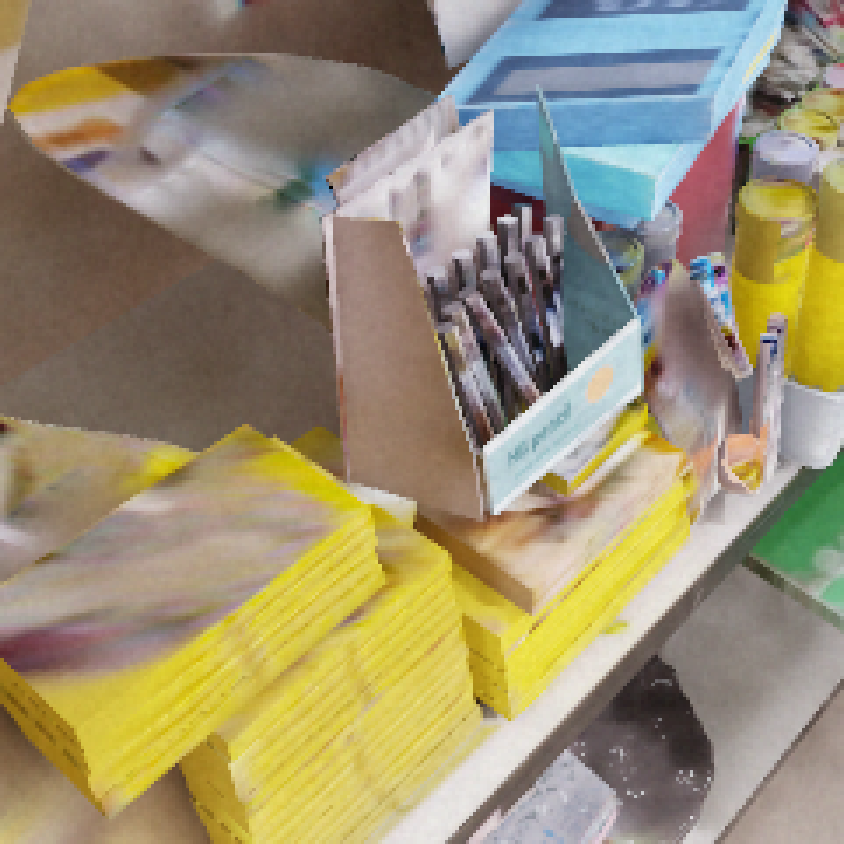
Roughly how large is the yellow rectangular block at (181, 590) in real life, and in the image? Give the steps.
Physical span ≈ 15.7 cm
Edges: (21, 728), (319, 473)
Span in the image = √((319 − 21)² + (728 − 473)²) = 392 px
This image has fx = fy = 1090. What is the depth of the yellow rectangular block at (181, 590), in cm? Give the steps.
Distance from the camera = focal length × physical span / span in the image = 1090 × 15.7 / 392 = 43.7 cm
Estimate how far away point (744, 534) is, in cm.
73.4
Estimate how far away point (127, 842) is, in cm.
51.5
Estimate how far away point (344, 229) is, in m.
0.504
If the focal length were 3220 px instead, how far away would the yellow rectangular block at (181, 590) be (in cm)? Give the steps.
Distance from the camera = focal length × physical span / span in the image = 3220 × 15.7 / 392 = 129.0 cm
